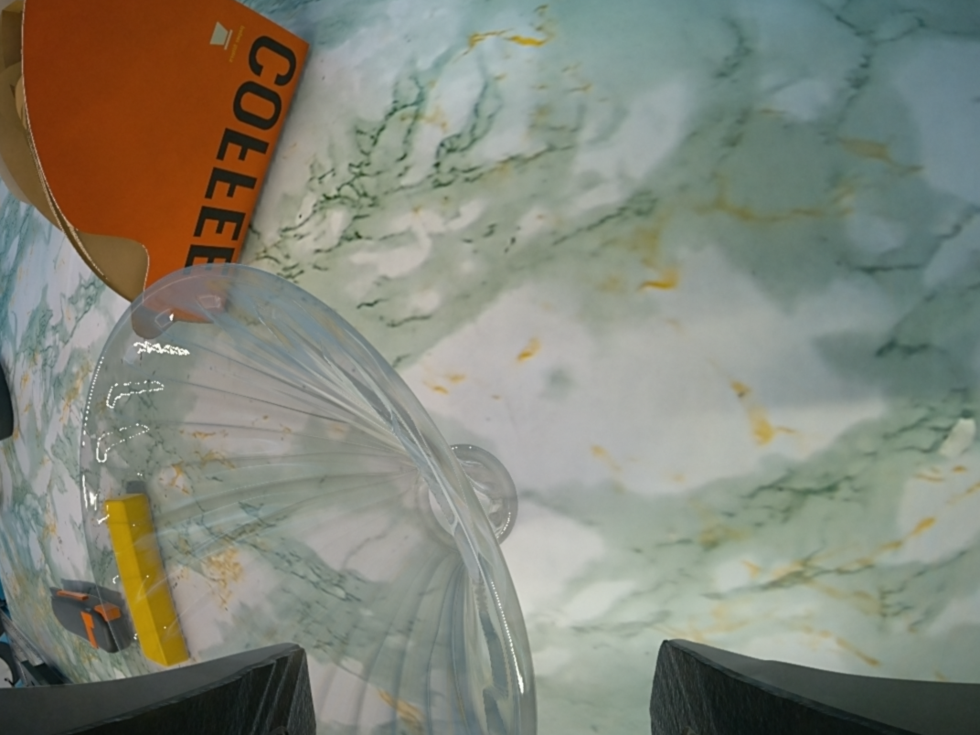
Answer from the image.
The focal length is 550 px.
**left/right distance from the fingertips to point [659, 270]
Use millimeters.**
42mm right

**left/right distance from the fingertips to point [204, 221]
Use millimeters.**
95mm left

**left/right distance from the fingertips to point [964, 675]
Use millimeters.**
126mm right

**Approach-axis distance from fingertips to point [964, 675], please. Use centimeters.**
around 2.3cm

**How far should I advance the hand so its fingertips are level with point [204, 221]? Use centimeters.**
around 10.6cm

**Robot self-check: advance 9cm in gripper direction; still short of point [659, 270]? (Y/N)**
N

